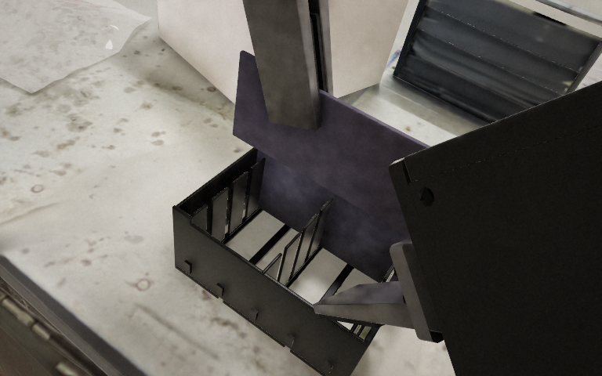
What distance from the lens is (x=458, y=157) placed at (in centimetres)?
8.8

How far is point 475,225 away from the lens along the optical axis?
89 mm

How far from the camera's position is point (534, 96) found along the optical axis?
0.384 metres

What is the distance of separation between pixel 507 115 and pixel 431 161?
353mm

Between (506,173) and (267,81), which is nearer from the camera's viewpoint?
(506,173)

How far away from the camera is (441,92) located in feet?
1.401

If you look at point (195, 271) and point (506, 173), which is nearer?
point (506, 173)

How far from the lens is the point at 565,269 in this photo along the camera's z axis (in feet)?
0.244

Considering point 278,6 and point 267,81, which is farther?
point 267,81

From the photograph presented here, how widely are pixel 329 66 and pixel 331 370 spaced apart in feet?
0.459

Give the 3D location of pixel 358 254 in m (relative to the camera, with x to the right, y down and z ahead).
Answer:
(0.033, 0.038, 0.255)

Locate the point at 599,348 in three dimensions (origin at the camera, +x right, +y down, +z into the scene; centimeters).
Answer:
(4.9, 2.6, 7.3)

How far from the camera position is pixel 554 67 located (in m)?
0.365

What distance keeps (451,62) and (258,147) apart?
0.863 feet

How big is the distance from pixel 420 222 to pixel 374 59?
12.50 inches

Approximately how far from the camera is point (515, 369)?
0.089m

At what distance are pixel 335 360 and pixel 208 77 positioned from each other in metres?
0.262

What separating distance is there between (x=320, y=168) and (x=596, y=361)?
5.67 inches

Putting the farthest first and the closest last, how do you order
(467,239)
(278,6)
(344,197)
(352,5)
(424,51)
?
(424,51) > (352,5) > (344,197) > (278,6) > (467,239)

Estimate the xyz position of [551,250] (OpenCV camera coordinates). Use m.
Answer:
(0.043, 0.011, 0.076)

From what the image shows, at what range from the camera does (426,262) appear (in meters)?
0.105

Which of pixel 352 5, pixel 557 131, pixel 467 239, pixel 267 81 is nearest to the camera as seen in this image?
pixel 557 131

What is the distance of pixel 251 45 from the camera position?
12.34 inches
